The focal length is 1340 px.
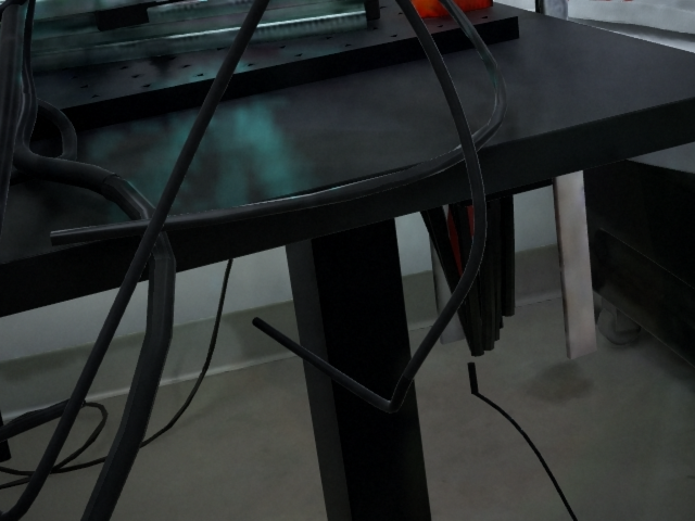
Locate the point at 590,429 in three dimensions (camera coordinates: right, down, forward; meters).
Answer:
(0.348, 0.242, 1.913)

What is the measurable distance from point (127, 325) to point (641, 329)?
0.846 metres

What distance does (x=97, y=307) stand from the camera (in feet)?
7.119

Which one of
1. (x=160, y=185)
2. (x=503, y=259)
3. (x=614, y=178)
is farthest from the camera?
(x=614, y=178)

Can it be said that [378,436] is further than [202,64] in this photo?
Yes

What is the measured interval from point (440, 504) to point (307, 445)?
27.3 centimetres

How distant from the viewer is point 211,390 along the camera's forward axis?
2190 mm

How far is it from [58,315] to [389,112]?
1.661m

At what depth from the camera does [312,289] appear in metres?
0.836

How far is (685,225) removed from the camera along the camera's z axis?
1.818 metres

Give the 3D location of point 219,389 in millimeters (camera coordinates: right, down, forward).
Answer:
(-209, 211, 2190)

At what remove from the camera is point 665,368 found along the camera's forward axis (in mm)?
2061

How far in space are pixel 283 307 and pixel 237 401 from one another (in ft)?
0.638

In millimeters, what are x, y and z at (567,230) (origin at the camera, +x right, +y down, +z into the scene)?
(129, -18, 782)

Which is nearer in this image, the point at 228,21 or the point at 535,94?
the point at 535,94

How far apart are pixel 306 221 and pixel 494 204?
6.53 inches

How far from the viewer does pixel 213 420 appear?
2.086 meters

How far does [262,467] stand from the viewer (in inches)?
75.91

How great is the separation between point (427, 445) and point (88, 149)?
4.602 feet

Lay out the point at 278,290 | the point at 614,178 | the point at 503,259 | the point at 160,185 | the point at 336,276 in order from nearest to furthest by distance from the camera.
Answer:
1. the point at 160,185
2. the point at 503,259
3. the point at 336,276
4. the point at 614,178
5. the point at 278,290

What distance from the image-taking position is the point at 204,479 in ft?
6.288

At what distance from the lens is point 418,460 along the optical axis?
0.885 meters

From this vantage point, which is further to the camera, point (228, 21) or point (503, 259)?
point (228, 21)
